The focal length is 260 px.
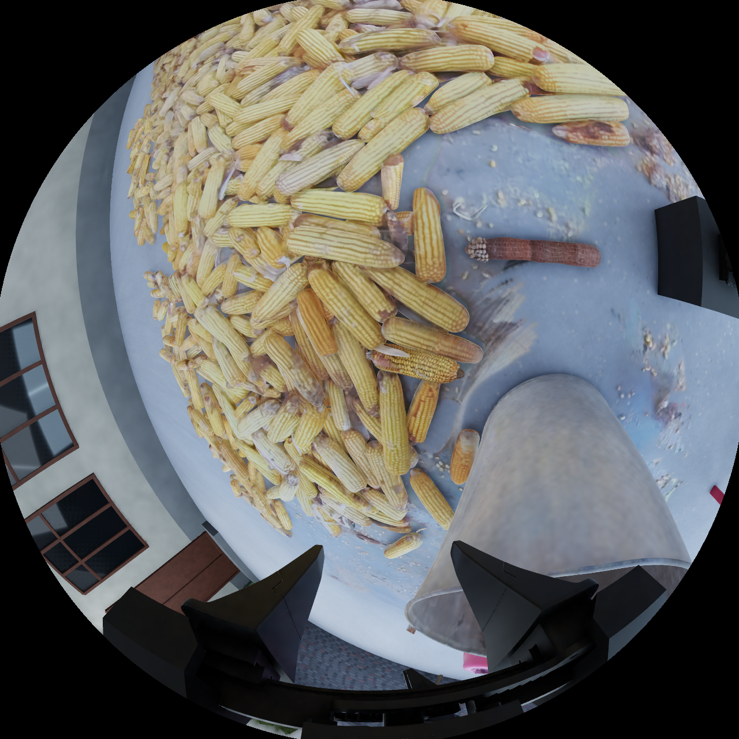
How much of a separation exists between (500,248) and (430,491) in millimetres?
493

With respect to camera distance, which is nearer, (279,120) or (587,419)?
(587,419)

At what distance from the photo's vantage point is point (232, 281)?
0.60m

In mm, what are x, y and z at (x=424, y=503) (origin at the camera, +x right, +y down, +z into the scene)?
(126, 305, 529)

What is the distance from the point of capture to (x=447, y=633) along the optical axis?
19.8cm

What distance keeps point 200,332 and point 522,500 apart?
941 millimetres

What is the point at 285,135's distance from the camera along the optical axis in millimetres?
380

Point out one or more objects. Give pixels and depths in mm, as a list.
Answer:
- long yellow ear (328, 485): 620 mm
- thick ear (328, 242): 382 mm
- orange ear (426, 396): 447 mm
- golden ear (421, 296): 380 mm

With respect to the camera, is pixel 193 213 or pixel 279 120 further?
pixel 193 213

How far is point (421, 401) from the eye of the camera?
0.45 m

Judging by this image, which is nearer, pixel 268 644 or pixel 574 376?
pixel 268 644

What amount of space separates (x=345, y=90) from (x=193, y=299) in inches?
29.41

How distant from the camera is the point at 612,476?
0.13 meters

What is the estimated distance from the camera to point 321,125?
34.2 centimetres

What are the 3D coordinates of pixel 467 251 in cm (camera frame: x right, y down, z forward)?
(14.8, -17.7, 34.3)

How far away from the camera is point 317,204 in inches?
15.65

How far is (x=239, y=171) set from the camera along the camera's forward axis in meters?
0.47

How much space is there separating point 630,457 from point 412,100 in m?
0.57
